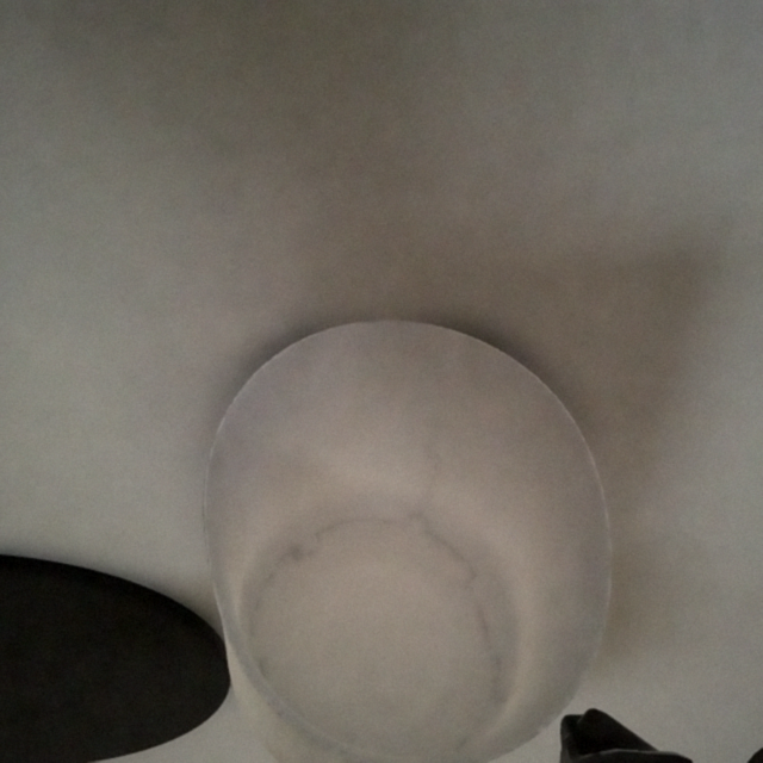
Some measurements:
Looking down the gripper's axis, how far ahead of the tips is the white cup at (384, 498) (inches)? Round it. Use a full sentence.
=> The white cup at (384, 498) lies ahead of the gripper tips, along the gripper axis, by 2 inches.
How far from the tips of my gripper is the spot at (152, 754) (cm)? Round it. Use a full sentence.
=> Distance from the claw tips to the spot at (152, 754) is estimated at 19 centimeters.
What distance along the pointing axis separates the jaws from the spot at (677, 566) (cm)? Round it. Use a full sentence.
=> The forward offset of the spot at (677, 566) from the gripper's fingertips along the approach axis is 8 centimeters.
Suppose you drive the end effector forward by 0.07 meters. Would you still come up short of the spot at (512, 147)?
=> no
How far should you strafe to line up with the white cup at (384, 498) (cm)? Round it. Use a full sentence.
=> Taken left-right from the claw, the white cup at (384, 498) is located 1 centimeter to the left.
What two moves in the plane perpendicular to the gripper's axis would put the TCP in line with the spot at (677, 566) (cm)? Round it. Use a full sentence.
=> In the tool frame, pointing the fingers straight at the spot at (677, 566) calls for a shift of 7 centimeters to the right and 4 centimeters down.
